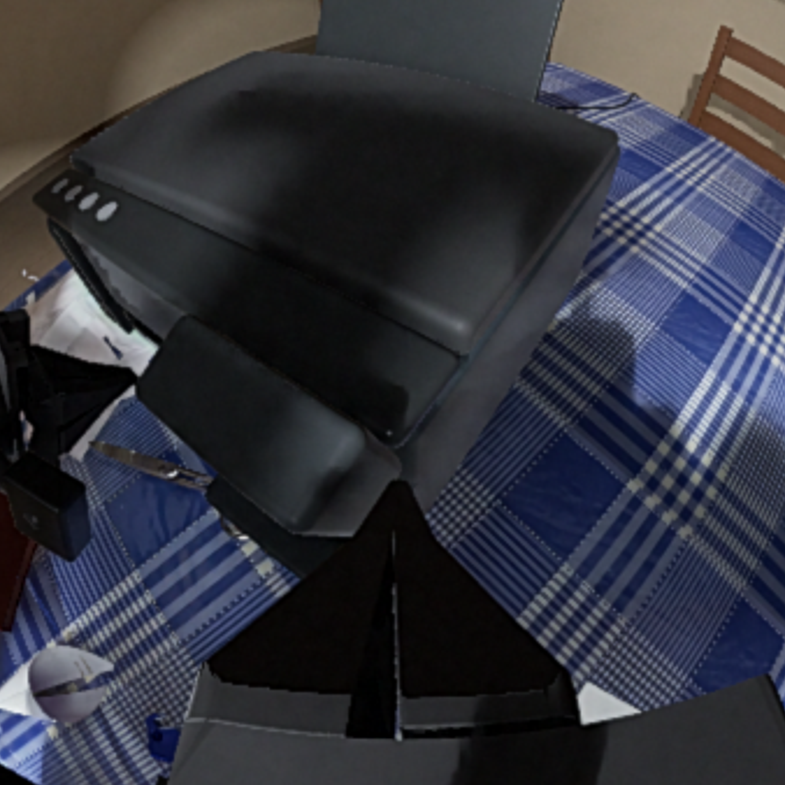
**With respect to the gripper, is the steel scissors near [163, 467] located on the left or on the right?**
left

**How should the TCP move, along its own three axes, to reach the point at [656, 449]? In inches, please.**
right by 7.4, down by 4.3, forward by 6.4

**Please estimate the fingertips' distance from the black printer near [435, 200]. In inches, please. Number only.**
5.2

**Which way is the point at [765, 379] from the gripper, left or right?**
right

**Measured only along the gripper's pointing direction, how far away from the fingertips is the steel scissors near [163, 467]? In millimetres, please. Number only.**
146

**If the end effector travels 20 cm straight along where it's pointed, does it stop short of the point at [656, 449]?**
No.

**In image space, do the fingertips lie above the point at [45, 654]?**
Yes.

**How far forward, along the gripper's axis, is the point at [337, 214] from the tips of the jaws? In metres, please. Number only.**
0.108

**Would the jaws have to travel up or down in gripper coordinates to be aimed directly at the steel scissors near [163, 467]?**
down

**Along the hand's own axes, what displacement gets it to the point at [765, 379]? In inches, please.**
right by 13.3, down by 3.0, forward by 8.6

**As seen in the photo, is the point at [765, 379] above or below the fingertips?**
Above.

